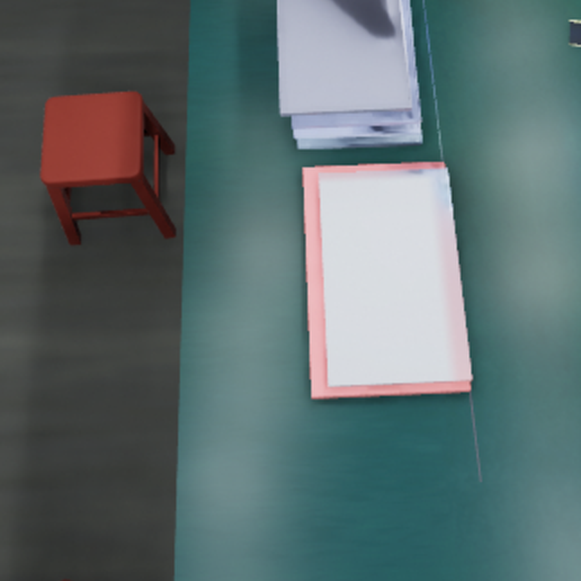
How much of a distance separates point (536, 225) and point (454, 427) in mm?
556

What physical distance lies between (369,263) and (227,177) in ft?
1.468

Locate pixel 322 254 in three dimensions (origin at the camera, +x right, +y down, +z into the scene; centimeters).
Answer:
(8.0, -9.0, 201.3)

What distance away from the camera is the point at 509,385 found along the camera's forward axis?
76.30 inches

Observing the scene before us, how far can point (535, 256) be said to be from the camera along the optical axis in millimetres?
2032

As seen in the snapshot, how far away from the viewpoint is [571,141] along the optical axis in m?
2.125

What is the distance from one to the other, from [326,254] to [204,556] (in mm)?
733

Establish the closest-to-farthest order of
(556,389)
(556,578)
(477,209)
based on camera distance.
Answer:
(556,578) < (556,389) < (477,209)

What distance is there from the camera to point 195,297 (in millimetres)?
2038

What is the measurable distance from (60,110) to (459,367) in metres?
1.500

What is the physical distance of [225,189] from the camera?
212.4cm

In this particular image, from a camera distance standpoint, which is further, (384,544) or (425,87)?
(425,87)

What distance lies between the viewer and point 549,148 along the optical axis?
6.958 feet

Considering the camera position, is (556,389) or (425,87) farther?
(425,87)

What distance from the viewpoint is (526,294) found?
78.87 inches

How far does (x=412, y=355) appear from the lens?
75.89 inches

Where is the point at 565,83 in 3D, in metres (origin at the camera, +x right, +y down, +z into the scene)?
(0.757, -0.568, 2.179)
